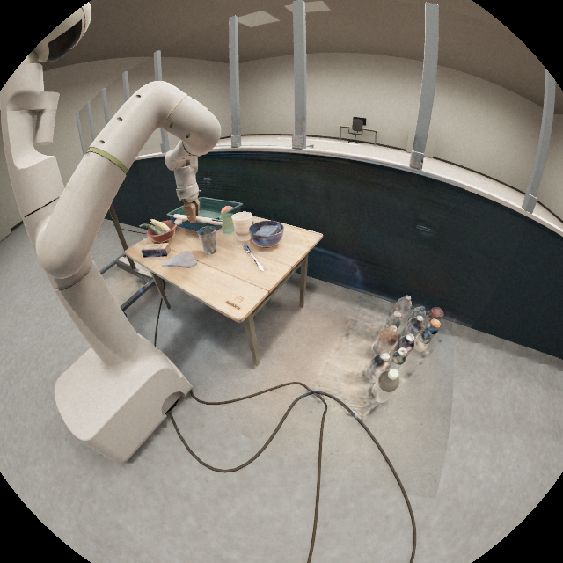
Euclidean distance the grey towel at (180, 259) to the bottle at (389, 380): 957mm
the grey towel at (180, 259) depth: 893mm
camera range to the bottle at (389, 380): 779mm
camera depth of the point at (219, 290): 756mm
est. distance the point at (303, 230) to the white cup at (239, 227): 308mm
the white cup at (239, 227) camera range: 941mm
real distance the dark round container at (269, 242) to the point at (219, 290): 280mm
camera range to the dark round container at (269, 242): 897mm
